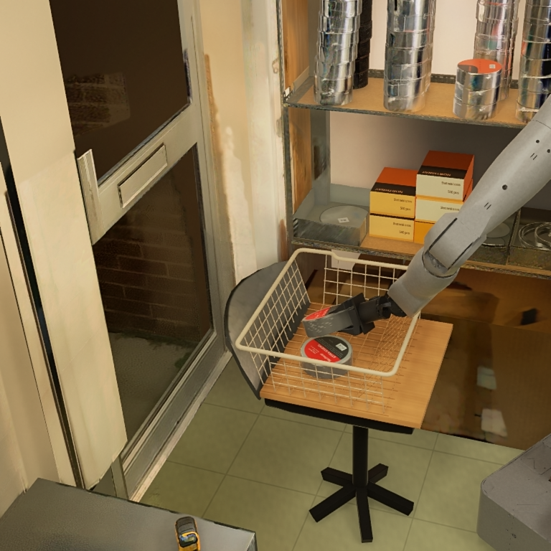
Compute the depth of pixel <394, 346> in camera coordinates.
The camera is separated from pixel <394, 346> by 266 cm.
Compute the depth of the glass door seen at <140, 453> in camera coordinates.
The camera is separated from the glass door seen at <140, 453> by 303 cm.
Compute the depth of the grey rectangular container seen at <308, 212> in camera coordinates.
The camera is separated from the grey rectangular container seen at <308, 212> by 329 cm.
